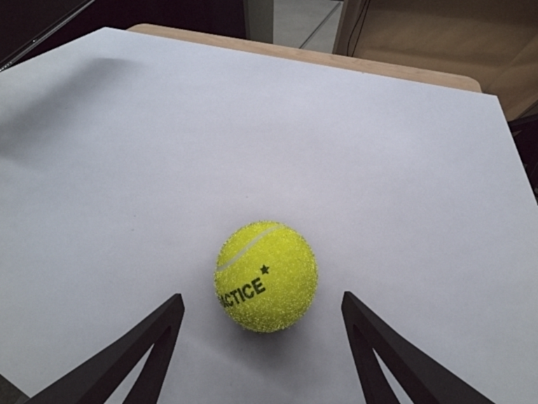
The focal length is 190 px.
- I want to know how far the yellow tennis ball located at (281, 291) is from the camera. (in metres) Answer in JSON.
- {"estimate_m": 0.096}
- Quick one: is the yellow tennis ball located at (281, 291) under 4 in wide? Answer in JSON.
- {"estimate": true}
